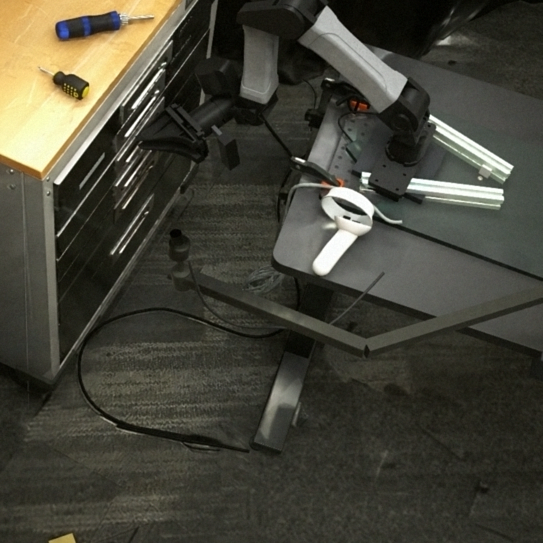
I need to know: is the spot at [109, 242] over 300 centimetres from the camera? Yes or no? No
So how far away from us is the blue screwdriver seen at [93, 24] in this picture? 186 centimetres
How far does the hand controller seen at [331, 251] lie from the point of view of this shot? 180 centimetres
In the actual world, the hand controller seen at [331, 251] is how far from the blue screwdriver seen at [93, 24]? 58 centimetres
